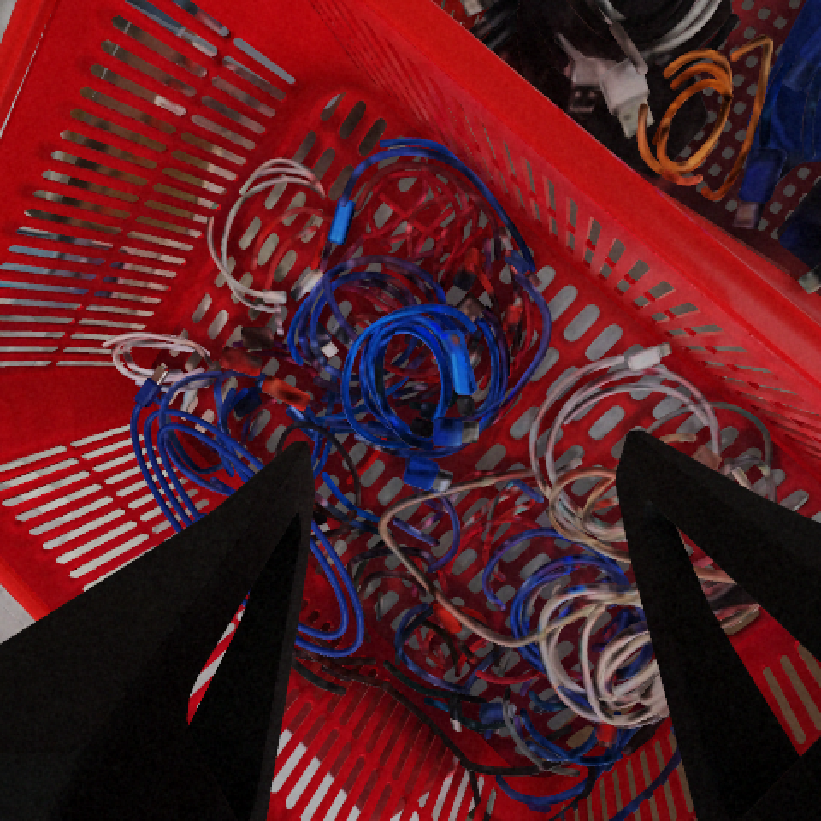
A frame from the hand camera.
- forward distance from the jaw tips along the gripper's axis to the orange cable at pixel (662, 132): 0.130 m
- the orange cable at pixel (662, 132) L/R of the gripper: right
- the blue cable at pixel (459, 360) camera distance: 0.234 m
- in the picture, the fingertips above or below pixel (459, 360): below
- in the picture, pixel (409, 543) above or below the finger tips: below
